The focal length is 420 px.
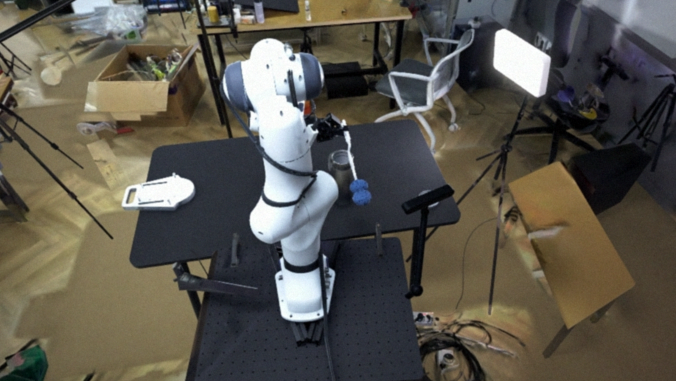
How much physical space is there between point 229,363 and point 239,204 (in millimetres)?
704

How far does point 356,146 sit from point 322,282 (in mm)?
916

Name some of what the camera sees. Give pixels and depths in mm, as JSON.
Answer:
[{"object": "brush", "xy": [360, 187], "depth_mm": 1400}, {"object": "metal plate", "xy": [173, 187], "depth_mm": 1788}]

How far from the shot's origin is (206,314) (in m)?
1.32

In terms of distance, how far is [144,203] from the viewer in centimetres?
173.4

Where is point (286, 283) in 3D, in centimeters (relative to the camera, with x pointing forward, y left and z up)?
(122.8, 15.0, -27.1)

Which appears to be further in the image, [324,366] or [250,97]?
[324,366]

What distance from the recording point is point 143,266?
1555mm

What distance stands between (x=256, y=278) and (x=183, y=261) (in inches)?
13.89

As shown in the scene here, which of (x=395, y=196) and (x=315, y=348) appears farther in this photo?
(x=395, y=196)

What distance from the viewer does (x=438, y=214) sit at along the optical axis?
169.6 cm

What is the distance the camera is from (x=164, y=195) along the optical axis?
1756mm

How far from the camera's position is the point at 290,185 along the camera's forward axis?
3.187 feet

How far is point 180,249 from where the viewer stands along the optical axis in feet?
5.23

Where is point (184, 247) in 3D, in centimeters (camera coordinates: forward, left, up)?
(160.0, 57.8, -21.5)

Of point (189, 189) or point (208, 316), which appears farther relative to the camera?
point (189, 189)

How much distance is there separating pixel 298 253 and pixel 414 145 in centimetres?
103.9

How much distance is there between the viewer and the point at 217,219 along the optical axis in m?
1.69
